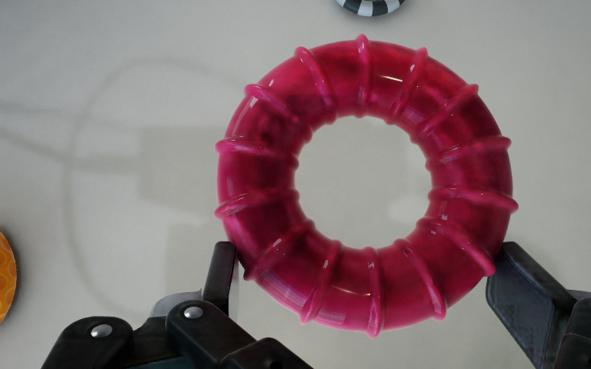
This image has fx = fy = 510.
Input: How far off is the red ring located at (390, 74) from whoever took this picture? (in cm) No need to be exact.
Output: roughly 16 centimetres
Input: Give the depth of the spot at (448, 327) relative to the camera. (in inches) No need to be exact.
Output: roughly 13 inches
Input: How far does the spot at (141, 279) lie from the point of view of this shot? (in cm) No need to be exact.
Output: roughly 32 centimetres
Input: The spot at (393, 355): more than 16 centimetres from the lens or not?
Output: yes
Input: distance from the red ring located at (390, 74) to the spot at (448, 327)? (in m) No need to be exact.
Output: roughly 0.21 metres
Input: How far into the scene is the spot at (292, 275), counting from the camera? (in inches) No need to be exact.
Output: roughly 6 inches
